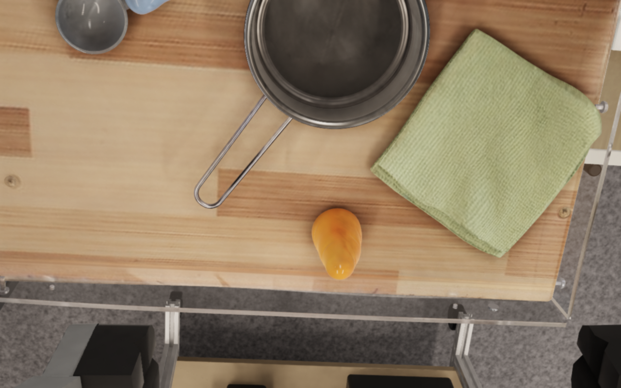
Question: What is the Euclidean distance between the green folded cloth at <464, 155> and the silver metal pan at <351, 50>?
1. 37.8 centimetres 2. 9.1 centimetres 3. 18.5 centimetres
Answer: 2.

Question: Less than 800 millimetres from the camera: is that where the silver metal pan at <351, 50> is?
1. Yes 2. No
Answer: 1.

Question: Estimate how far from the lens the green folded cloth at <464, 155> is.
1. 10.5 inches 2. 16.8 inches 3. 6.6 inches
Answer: 2.

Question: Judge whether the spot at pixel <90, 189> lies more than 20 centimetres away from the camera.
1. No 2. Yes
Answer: 2.

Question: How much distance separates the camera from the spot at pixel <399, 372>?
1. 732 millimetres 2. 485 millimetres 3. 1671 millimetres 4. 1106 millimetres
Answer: 4.

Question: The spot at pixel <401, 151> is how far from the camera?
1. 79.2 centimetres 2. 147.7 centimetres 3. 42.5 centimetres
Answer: 3.

